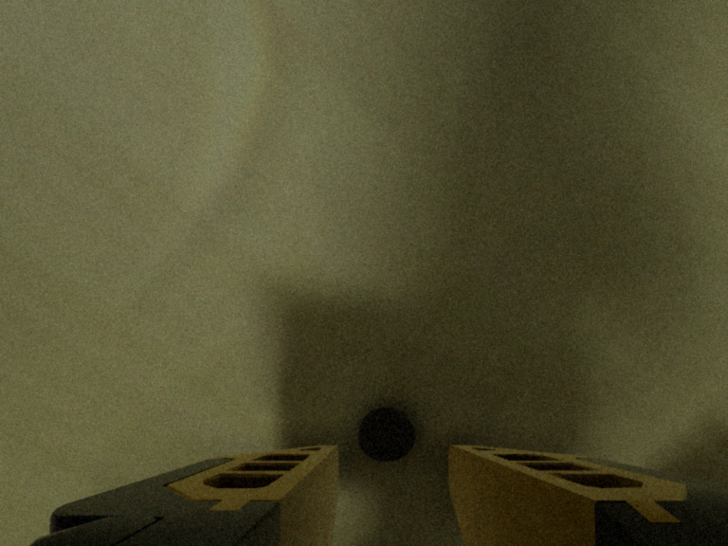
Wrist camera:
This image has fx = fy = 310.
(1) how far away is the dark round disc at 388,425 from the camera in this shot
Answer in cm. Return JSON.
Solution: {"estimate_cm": 10.2}
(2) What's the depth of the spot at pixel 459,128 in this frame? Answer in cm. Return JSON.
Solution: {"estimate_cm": 8.7}
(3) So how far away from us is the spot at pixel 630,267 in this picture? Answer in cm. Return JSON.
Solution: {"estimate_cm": 9.6}
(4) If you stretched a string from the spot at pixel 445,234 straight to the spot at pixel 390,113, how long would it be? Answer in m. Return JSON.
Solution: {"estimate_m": 0.038}
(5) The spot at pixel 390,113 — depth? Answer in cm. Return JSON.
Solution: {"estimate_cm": 8.6}
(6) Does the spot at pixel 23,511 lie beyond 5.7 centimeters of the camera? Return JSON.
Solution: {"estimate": true}
